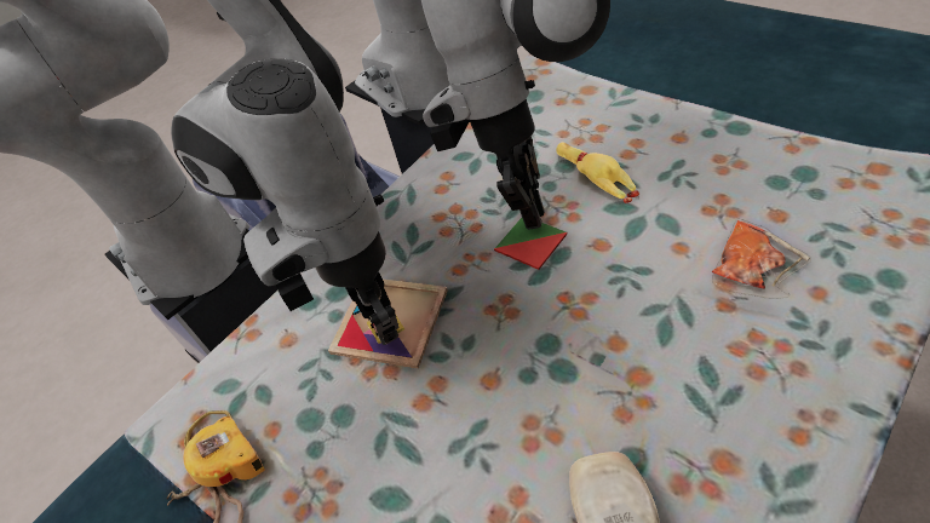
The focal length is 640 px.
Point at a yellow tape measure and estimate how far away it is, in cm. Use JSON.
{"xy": [219, 448], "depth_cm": 69.7}
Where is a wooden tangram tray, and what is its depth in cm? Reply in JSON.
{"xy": [424, 309], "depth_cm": 81.9}
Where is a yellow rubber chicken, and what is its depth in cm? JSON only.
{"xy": [591, 165], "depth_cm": 90.2}
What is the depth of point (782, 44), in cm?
106.2
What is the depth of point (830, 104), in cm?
94.6
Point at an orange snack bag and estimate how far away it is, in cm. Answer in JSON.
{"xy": [750, 268], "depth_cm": 76.1}
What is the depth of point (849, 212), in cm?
80.7
